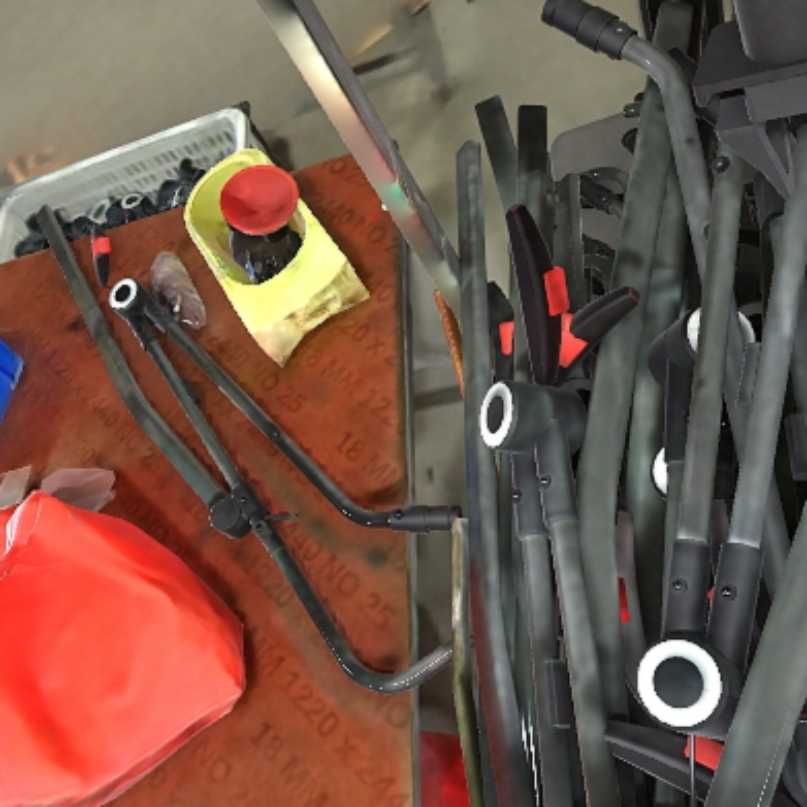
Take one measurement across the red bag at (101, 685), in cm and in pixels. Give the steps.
Real span: about 32.4 cm
Opposite edges: (67, 503), (121, 793)
Apparent span = sqrt((121 - 67)^2 + (793 - 503)^2) = 295 px
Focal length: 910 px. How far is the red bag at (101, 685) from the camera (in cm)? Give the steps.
Depth = focal length * real span / apparent span = 910 * 32.4 / 295 = 99.9 cm
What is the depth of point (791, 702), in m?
0.47
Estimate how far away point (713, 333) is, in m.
0.59
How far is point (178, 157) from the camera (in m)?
1.89
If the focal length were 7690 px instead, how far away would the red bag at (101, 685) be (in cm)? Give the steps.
Depth = focal length * real span / apparent span = 7690 * 32.4 / 295 = 844.6 cm
